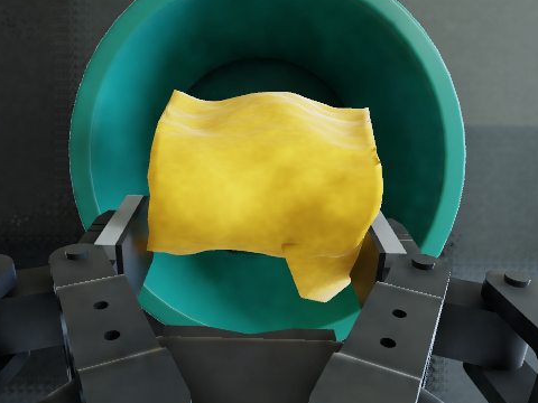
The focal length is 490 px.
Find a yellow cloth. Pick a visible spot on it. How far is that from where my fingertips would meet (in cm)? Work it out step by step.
Where the fingertips would meet: pixel (250, 229), depth ≈ 15.4 cm
Yellow cloth: pixel (226, 198), depth ≈ 12.3 cm
Ahead = object depth - fingertip depth = 12.3 - 15.4 = -3.1 cm
Right of the fingertips ≈ -0.6 cm
Down from the fingertips ≈ -0.8 cm
Straight-line distance = √(ahead² + right² + down²) = √((-3.1)² + (-0.6)² + (-0.8)²) = 3.3 cm
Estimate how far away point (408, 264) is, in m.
0.110
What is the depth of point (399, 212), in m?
0.238
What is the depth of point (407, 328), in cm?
8.0
